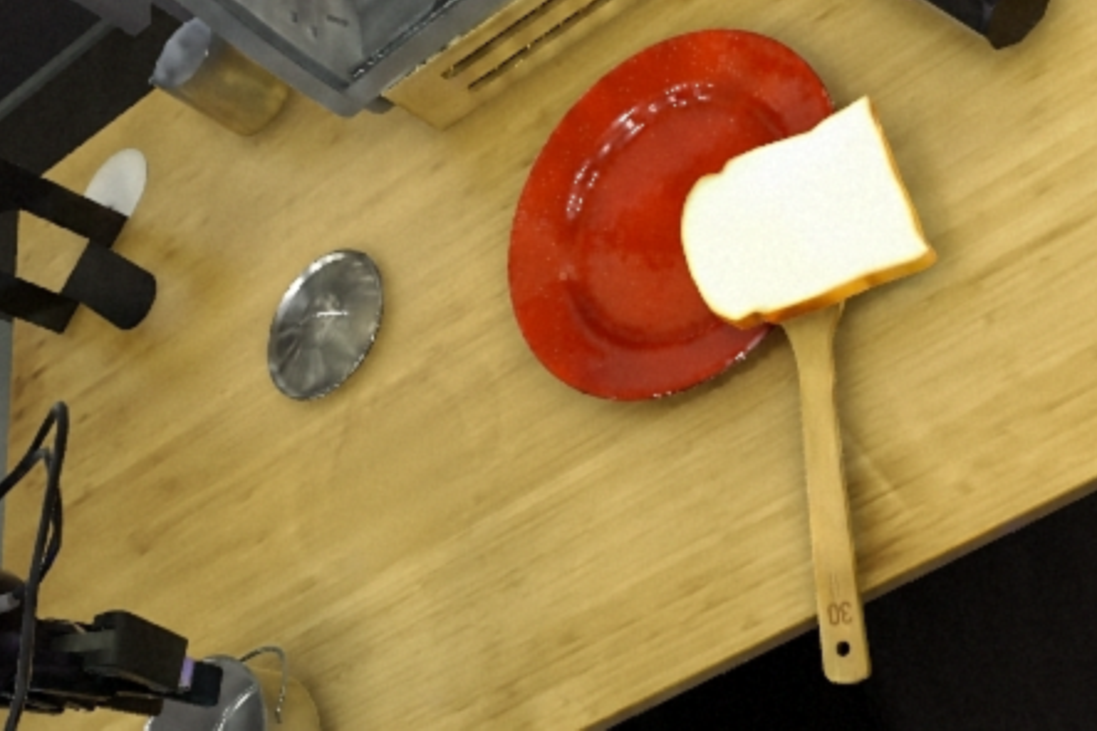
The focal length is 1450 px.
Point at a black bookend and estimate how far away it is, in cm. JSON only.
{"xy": [95, 271], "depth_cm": 130.3}
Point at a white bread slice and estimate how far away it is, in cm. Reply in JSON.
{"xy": [766, 246], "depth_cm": 82.8}
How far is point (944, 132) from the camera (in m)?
0.86
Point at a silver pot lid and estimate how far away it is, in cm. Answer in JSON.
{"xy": [315, 338], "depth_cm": 109.0}
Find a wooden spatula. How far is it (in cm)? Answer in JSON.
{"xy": [813, 372], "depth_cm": 81.0}
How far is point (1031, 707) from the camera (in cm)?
148.7
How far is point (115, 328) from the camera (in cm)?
125.3
